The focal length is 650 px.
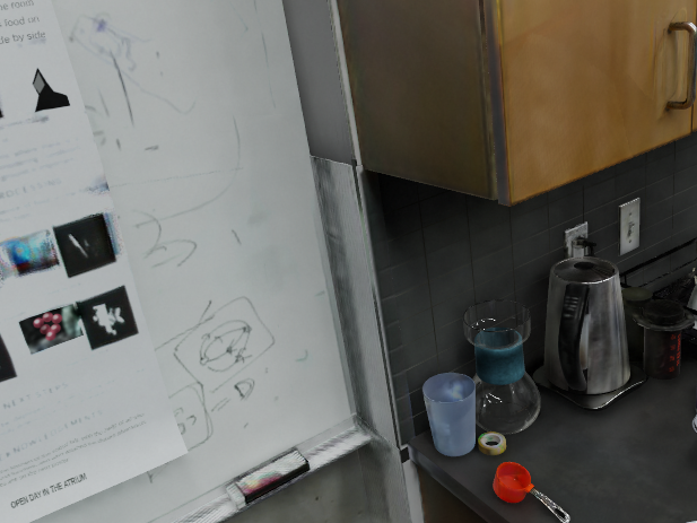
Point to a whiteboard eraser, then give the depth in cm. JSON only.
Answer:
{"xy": [296, 463], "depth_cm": 117.2}

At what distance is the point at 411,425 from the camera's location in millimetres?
1156

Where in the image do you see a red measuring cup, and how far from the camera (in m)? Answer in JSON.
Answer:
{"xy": [512, 484], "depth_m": 1.014}

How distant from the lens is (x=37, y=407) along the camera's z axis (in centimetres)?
92.8

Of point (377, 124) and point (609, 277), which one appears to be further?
point (609, 277)

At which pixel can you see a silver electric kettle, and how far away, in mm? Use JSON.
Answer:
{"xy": [602, 347], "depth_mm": 1137}

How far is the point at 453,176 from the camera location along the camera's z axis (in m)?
0.79

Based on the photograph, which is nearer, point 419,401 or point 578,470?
point 578,470

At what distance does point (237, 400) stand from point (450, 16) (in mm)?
725

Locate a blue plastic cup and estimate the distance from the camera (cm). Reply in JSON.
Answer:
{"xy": [441, 390], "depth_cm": 113.8}

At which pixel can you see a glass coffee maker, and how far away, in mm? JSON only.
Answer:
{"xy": [498, 349], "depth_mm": 1064}

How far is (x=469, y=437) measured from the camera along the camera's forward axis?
1.09 m

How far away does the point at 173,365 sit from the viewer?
1.04 metres

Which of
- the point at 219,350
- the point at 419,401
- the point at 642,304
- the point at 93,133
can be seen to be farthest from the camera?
the point at 642,304

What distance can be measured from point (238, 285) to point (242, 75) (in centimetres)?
33.4

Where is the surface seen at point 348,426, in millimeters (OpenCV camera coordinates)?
(0, 325, 1276)

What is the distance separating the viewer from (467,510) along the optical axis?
3.561ft

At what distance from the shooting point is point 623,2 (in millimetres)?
740

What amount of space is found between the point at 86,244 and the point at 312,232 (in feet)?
1.22

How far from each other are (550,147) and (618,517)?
0.56 m

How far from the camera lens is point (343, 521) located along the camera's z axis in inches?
53.65

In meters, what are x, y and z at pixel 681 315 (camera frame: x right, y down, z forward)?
(0.600, 0.098, 1.159)
